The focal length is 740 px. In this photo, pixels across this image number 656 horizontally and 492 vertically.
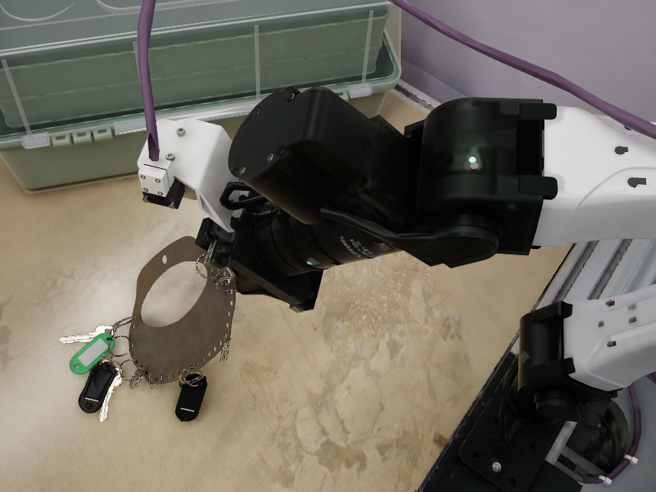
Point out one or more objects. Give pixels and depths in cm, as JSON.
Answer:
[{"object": "metal key holder plate", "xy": [212, 316], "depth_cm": 62.7}]

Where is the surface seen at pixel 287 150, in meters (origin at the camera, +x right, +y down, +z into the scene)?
(-0.021, -0.050, 0.384)

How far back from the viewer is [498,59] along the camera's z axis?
1.446 ft

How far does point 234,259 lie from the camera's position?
1.576 ft

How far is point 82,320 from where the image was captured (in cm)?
72.9

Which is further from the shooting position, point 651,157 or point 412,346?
point 412,346

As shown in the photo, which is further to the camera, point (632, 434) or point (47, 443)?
point (632, 434)

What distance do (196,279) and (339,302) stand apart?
0.493 feet

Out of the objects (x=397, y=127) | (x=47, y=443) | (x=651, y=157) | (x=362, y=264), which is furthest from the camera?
(x=397, y=127)

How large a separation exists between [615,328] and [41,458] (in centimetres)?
50.7

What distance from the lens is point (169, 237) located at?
2.562 feet

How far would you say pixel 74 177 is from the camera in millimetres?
777

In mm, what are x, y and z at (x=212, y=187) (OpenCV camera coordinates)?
(-73, -37, 463)

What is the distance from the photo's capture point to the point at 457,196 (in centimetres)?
37.6

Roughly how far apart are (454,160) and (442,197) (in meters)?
0.02

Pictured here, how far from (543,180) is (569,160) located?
0.71 inches

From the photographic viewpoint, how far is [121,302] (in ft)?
2.43

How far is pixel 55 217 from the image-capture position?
2.549 feet
